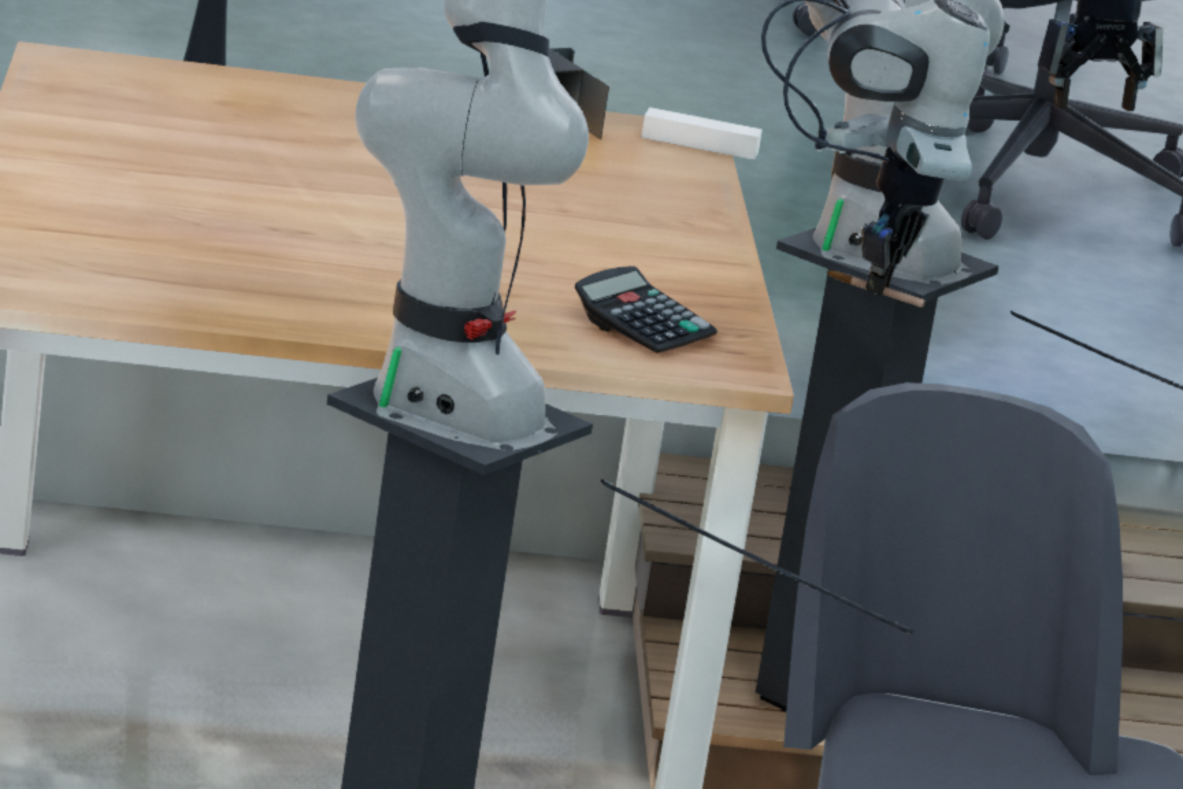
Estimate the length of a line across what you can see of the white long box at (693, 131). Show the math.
Actual size ~ 16.8 cm
Opposite edges: (643, 122), (759, 145)
Apparent size = sqrt((759 - 643)**2 + (145 - 122)**2) = 118 px
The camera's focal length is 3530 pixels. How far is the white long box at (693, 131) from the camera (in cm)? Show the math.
Distance from the camera = focal length * actual size / apparent size = 3530 * 16.8 / 118 = 502.6 cm
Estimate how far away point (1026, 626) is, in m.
4.089
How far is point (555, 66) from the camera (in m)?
4.999
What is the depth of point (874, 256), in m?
4.092
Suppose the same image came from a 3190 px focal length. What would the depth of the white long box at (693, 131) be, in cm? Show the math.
Distance from the camera = focal length * actual size / apparent size = 3190 * 16.8 / 118 = 454.2 cm
